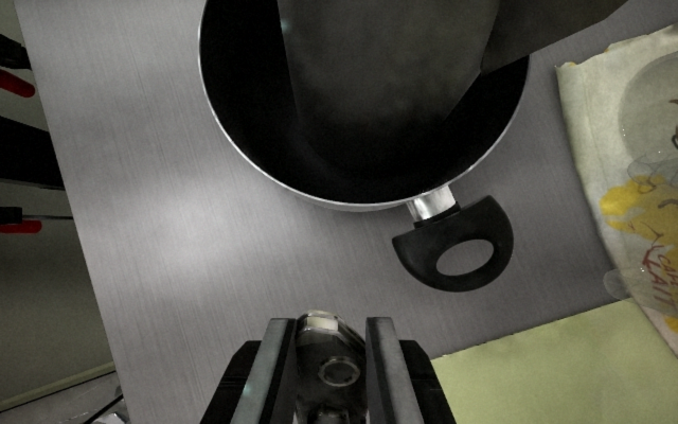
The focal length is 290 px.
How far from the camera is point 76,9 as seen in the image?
32.8 centimetres

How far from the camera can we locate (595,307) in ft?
0.972

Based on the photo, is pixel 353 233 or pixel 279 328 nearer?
pixel 279 328

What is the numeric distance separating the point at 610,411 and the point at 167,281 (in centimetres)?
46.4

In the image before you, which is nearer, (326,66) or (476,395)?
(326,66)

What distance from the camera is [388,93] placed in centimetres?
14.3

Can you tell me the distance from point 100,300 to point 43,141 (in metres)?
0.373

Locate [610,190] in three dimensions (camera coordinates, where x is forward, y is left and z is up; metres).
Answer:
(0.303, -0.282, 0.023)

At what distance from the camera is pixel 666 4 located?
0.322 m

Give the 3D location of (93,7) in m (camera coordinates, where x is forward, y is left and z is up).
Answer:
(0.328, 0.275, 0.229)

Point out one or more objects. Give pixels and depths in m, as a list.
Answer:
- cream printed sheet [586,129]: 0.305 m

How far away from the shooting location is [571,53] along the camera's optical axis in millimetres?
318

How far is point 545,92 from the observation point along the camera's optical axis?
0.315 metres

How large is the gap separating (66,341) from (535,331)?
1648 millimetres

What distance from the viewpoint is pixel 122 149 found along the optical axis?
1.033 ft

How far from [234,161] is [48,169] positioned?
16.76 inches

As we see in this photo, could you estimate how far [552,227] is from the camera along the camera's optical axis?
0.999ft

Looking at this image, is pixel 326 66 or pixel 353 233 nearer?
pixel 326 66
